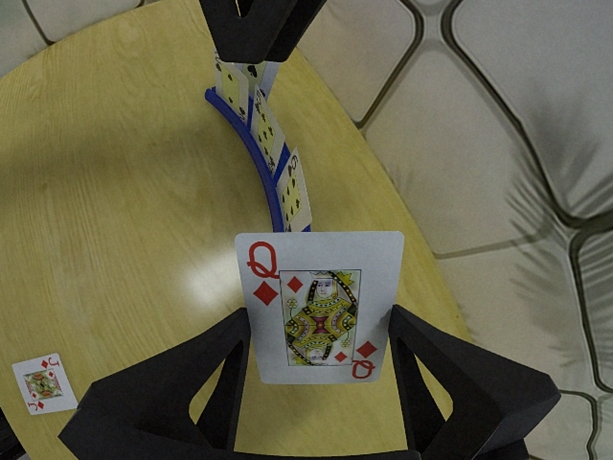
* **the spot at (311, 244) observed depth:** 10.0 cm.
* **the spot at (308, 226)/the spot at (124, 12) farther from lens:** The spot at (124, 12).
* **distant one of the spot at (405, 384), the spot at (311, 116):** The spot at (311, 116).
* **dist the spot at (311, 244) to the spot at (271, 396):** 21.6 cm.
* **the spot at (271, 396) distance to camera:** 24.1 cm.
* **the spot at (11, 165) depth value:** 20.7 cm.
